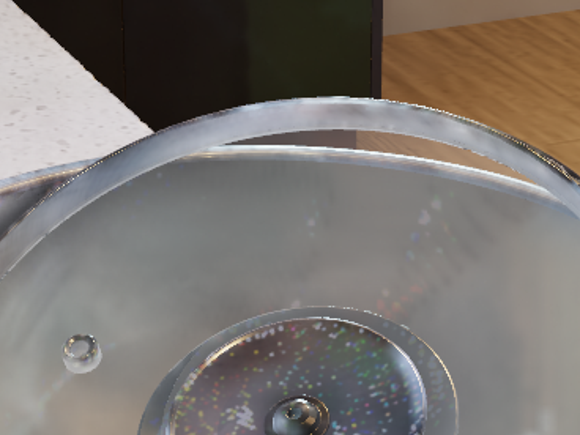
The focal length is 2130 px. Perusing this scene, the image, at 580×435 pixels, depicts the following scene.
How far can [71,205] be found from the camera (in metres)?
0.516

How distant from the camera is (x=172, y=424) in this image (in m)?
0.485

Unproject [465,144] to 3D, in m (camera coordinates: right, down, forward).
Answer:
(0.042, -0.018, 0.510)

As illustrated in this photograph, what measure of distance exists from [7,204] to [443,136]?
10.7cm

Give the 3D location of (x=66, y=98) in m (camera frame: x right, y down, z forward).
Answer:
(-0.084, -0.045, 0.810)

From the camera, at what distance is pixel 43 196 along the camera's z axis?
52.4 centimetres

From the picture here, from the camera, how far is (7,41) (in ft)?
2.862

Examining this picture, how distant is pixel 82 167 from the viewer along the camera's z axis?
53.0 cm

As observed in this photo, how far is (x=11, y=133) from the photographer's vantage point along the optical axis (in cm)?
77.6

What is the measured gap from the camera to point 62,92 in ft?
2.679

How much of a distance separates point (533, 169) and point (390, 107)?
0.129 ft

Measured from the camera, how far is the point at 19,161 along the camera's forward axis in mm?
750

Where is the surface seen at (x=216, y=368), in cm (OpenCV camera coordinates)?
(-1.7, 3.5, 49.5)

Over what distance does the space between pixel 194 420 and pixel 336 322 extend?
4.1 cm

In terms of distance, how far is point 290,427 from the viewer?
1.565 feet
